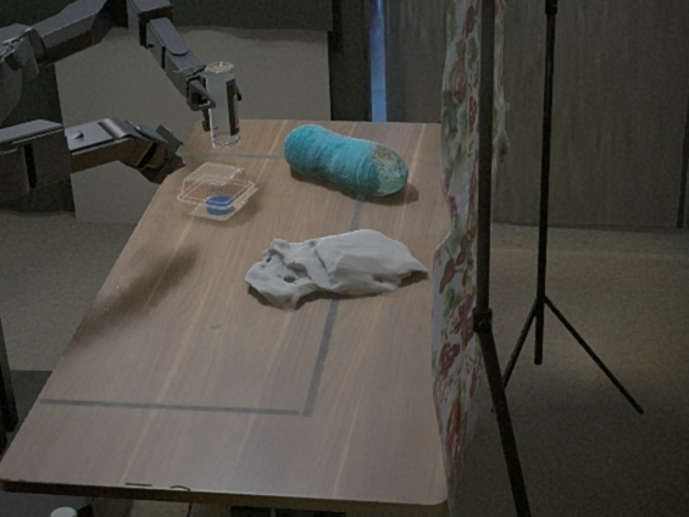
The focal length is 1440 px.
**Question:** How far away does the blue yarn at pixel <317, 154> sit from the point where this was shot? Reply in plain English.
**Answer:** I'd say 3.19 m.

**Question:** Is the blue yarn at pixel <317, 154>'s width under 0.2 m? (Y/N)
**Answer:** Y

**Question:** Planning a pinch grasp: is the clear clamshell container at pixel <221, 183> narrower than the 0.1 m finger gap? (Y/N)
**Answer:** N

**Question:** what depth is the clear clamshell container at pixel <221, 183> at
Reply in plain English.
**Answer:** Estimated at 3.06 m.

